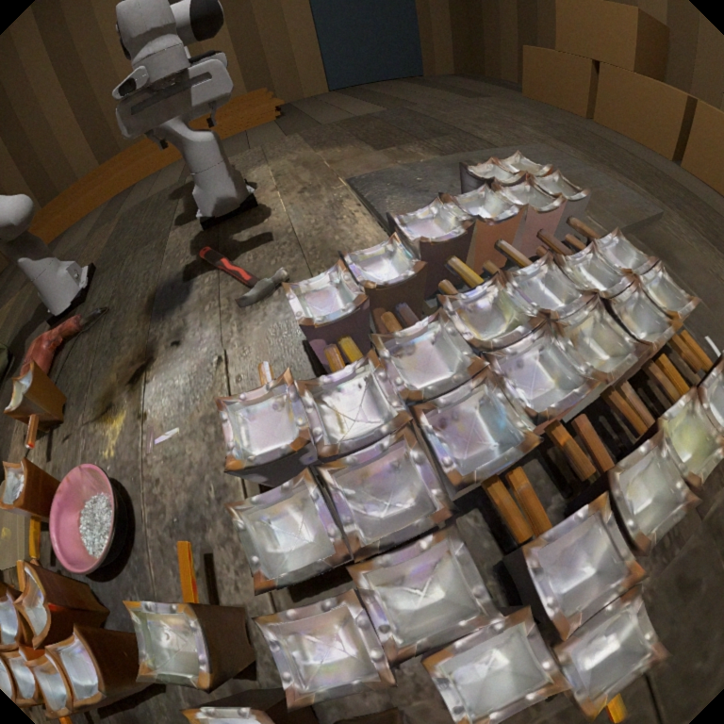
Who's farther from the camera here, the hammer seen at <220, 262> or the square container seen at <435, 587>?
The hammer.
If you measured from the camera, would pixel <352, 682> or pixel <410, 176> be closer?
Pixel <352, 682> is the nearer one.
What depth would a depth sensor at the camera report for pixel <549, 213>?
Depth: 434 millimeters.
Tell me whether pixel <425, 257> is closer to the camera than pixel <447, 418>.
no
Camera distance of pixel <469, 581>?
212 millimeters from the camera.
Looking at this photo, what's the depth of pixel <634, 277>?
It's roughly 348 millimeters from the lens.
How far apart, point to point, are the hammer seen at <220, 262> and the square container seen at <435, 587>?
It comes to 703 millimeters.
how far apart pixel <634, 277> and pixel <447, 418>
Roughly 344 millimeters.
